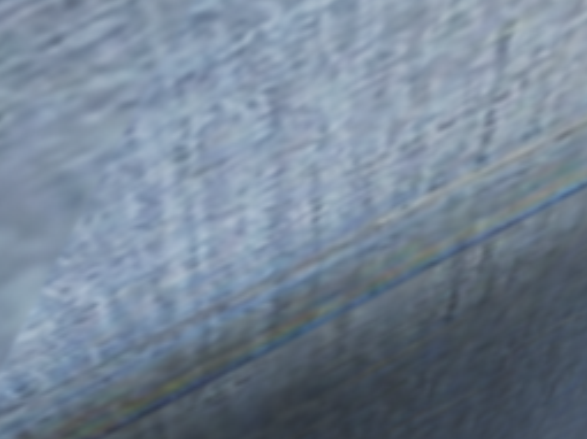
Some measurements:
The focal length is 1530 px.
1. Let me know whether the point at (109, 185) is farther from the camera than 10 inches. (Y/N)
N.
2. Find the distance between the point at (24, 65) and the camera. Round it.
Estimated at 6 inches.
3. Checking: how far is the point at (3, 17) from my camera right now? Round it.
It's about 5 inches away.
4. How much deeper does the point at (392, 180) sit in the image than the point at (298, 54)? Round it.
I'd say 2 inches.
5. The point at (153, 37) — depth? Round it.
The point at (153, 37) sits about 6 inches away.
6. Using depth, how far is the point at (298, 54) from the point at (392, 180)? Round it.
Straight line: 2 inches.
